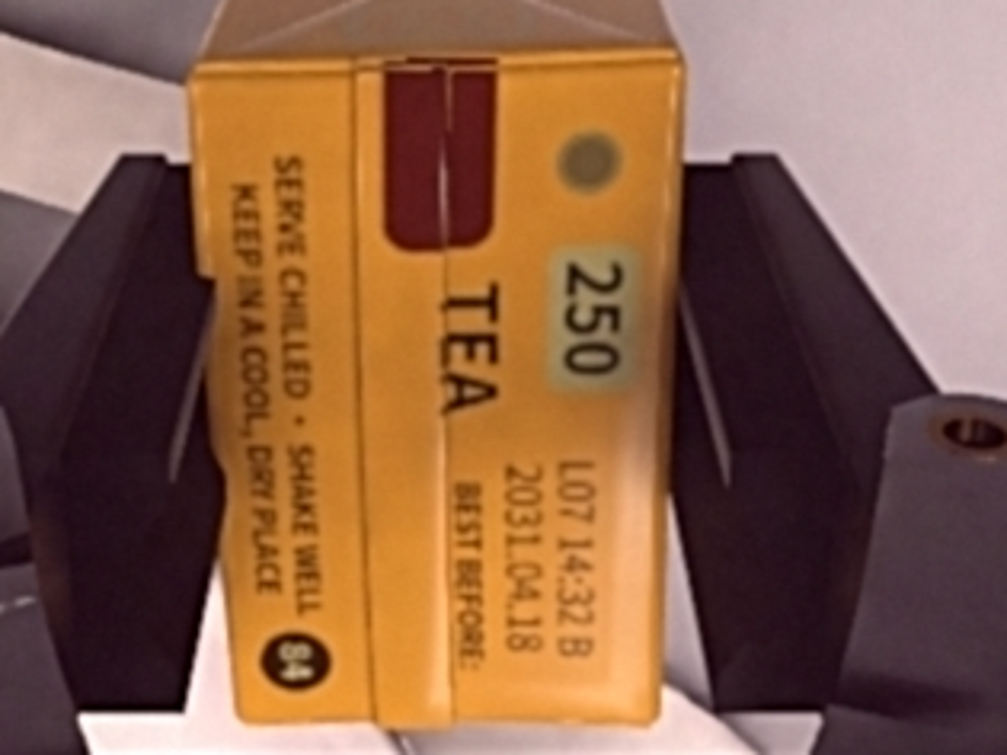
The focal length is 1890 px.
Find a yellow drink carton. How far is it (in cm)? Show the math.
Location: (442, 363)
Endpoints: (198, 265), (676, 265)
Size in the image = 676 - 198 = 478 px
Actual size ≈ 3.9 cm
Distance = focal length · actual size / size in the image = 1890 · 3.9 / 478 = 15.4 cm
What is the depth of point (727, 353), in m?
0.142
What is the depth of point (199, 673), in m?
0.255
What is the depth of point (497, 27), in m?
0.154
